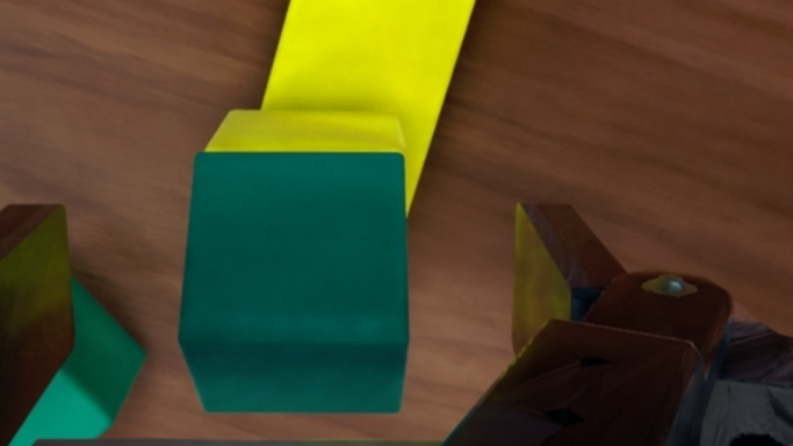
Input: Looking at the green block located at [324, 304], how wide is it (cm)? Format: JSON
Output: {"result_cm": 2.9}
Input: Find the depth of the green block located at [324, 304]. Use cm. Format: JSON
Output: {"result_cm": 13.1}
